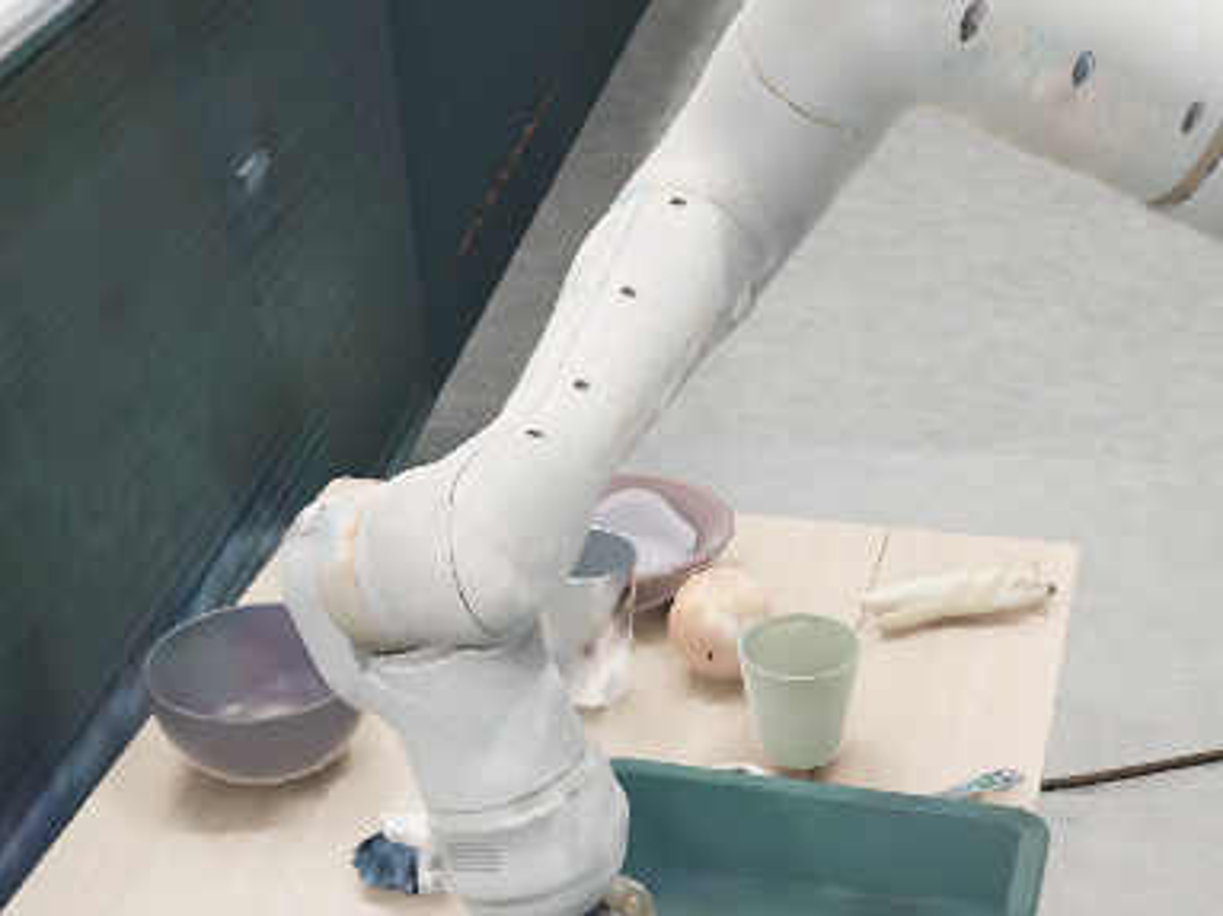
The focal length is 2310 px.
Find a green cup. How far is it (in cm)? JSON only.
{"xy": [787, 681], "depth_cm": 142.7}
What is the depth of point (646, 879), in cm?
137.6
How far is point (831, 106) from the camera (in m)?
1.180
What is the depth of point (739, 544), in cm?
172.3
